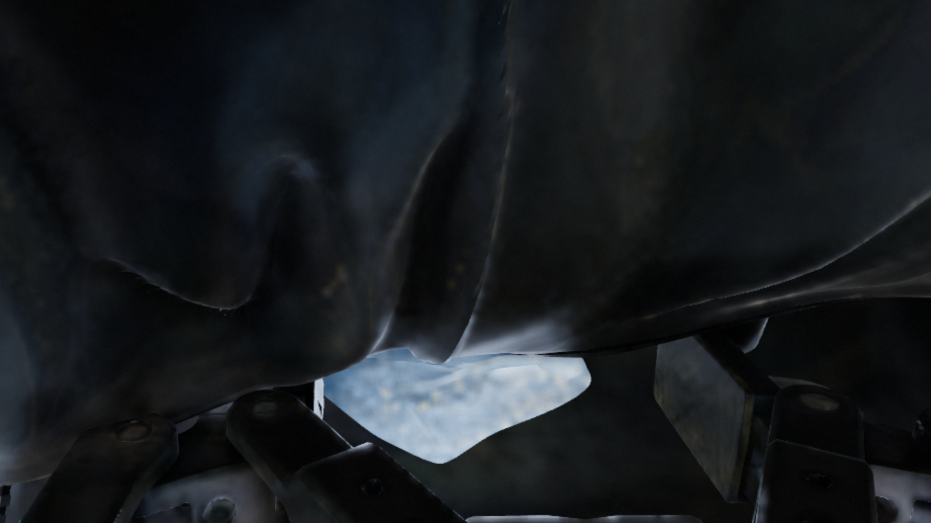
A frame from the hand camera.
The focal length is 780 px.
Q: How far in front of the end effector tip, along its axis, is the point at column 852, row 364 (centimeters)? Answer in JSON.
A: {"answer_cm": 5.1}
Q: What is the up/down distance the TCP must travel in the tool frame to align with the point at column 852, row 364 (centimeters)? Answer in JSON. Positive means down.
A: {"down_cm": 3.6}
Q: By how much, and which way, is the point at column 852, row 364 off to the side of the gripper (centimeters)? Answer in JSON. Use signs: + is right.
A: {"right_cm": 12.3}
